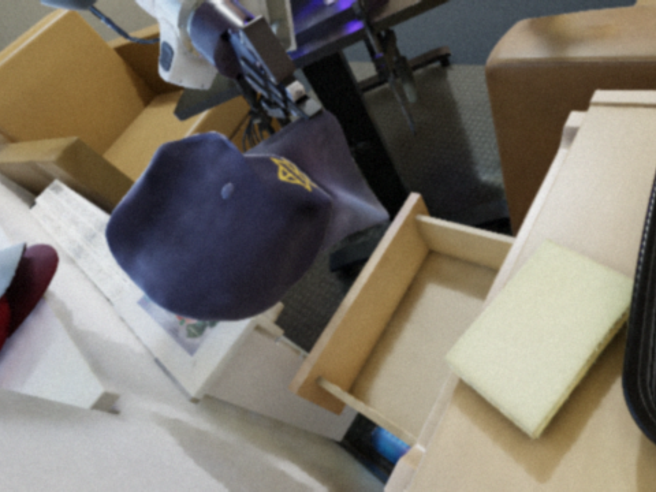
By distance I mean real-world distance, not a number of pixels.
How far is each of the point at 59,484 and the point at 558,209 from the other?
38.6cm

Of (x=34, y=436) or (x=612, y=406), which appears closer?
(x=612, y=406)

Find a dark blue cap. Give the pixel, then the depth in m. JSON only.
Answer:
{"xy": [234, 265], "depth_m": 0.314}

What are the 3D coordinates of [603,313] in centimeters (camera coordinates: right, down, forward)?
(16.7, 4.1, 21.2)

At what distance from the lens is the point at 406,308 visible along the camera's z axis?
689 mm

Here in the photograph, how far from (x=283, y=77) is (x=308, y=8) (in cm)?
40.6

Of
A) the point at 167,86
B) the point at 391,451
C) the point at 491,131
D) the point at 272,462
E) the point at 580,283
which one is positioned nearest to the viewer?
the point at 580,283

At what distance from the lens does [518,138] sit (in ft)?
1.861

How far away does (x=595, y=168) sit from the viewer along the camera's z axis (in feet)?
0.960

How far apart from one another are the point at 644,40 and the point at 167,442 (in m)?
0.647

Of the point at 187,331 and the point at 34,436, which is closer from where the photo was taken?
the point at 34,436

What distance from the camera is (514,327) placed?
233mm

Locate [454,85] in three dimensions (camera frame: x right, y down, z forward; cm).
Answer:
(56.4, -70.8, 162.6)

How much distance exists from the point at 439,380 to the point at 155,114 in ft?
5.393

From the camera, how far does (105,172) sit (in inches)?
49.37

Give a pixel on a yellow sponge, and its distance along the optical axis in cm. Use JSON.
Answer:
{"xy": [504, 358], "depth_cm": 22.6}

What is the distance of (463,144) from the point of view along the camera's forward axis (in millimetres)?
1398

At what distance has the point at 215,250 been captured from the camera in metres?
0.323

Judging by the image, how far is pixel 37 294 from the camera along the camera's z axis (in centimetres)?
50.0
